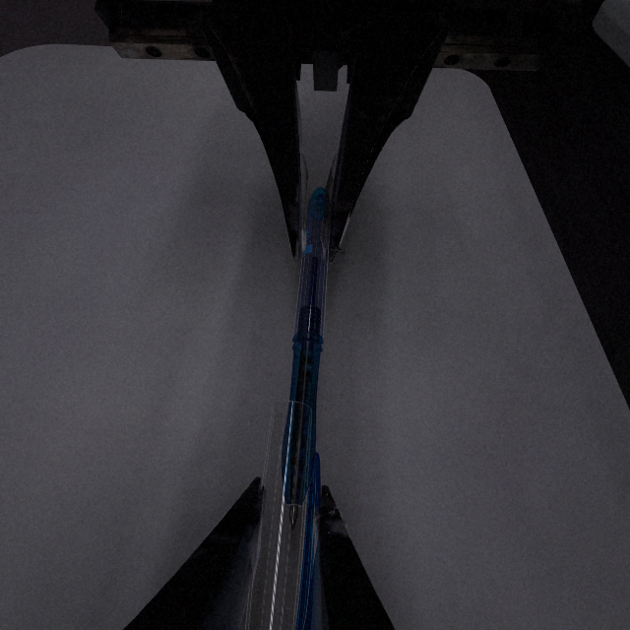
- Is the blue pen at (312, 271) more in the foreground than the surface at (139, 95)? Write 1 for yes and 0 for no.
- 1
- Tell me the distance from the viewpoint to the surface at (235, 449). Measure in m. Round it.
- 0.16 m or so.
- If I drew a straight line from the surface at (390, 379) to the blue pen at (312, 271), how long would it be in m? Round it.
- The distance is about 0.07 m.
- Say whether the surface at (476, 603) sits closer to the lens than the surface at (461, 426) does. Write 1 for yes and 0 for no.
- 1
